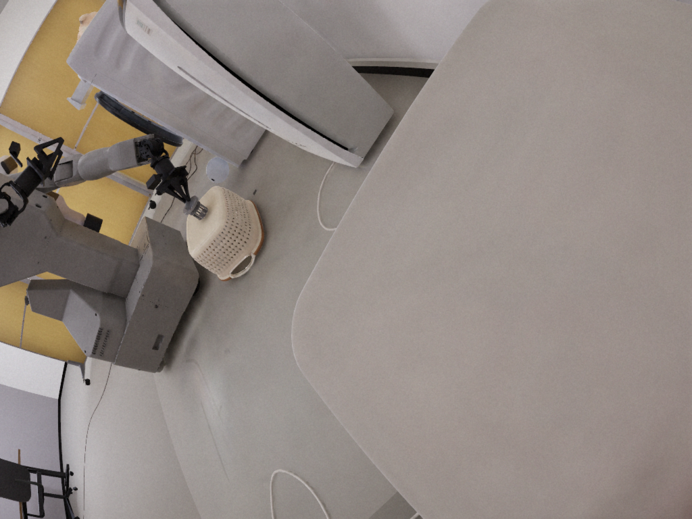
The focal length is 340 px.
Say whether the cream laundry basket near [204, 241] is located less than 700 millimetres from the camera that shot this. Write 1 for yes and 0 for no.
0

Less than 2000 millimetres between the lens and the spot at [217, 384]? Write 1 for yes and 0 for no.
1

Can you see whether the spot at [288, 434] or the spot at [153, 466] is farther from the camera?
The spot at [153, 466].

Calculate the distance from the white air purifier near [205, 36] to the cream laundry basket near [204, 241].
586 millimetres.

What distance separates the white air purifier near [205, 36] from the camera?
488 millimetres.

